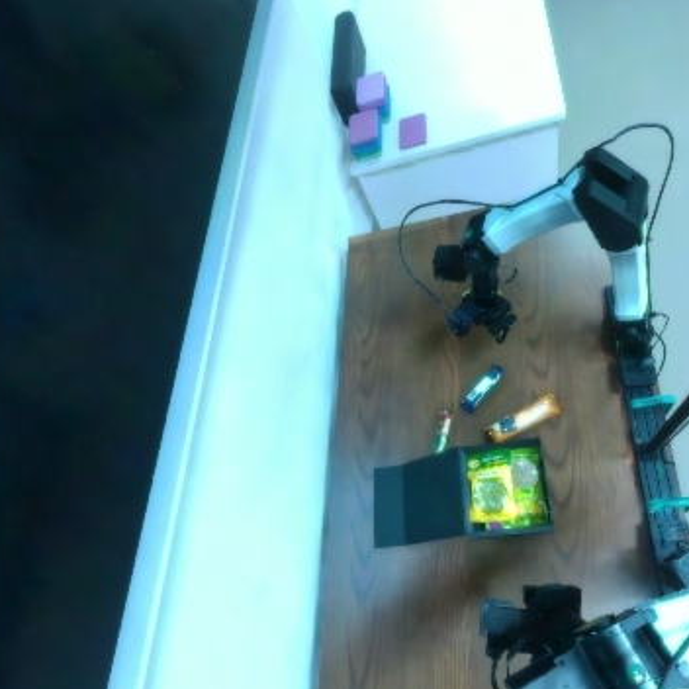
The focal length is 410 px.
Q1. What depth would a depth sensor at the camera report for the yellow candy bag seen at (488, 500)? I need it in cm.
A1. Maybe 80.2 centimeters.

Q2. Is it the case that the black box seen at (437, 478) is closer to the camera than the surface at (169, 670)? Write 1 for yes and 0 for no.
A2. 0

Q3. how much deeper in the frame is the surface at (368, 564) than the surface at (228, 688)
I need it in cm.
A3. About 19.6 centimeters.

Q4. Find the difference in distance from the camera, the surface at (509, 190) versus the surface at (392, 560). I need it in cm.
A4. Roughly 77.8 centimeters farther from the camera.

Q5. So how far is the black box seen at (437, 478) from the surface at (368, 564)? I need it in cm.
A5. Around 26.6 centimeters, point to point.

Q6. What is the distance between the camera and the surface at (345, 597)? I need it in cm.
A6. It's roughly 86.8 centimeters from the lens.

